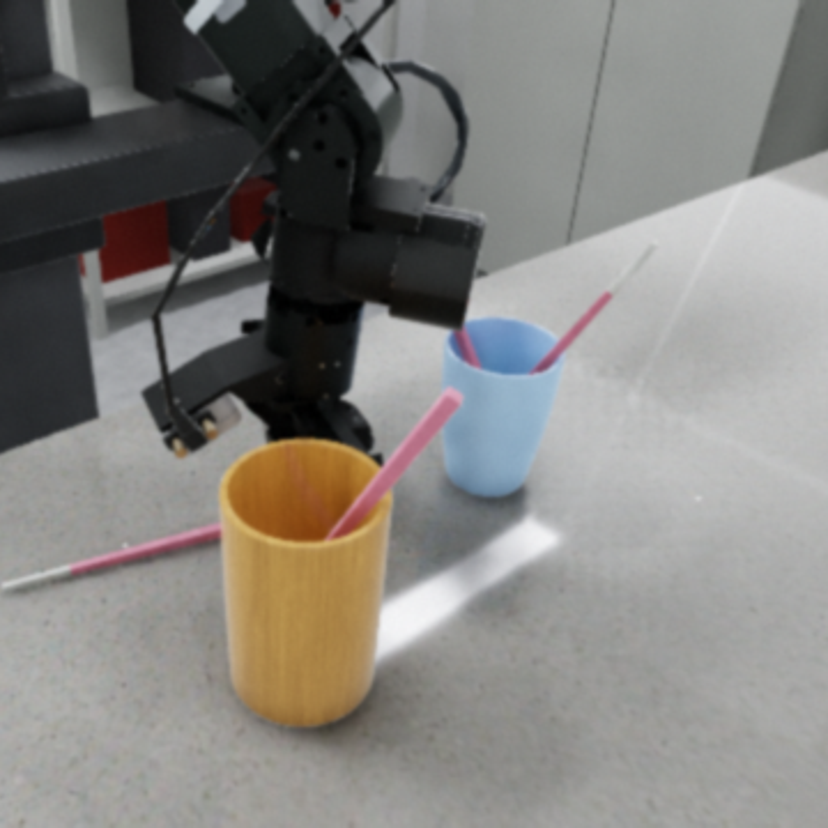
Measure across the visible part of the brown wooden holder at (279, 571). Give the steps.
True size ≈ 14.8 cm
Opposite edges: (305, 439), (305, 726)
Size in pixels = 726 - 439 = 287 px
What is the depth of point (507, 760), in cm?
48.2
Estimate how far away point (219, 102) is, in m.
0.881
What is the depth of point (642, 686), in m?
0.524
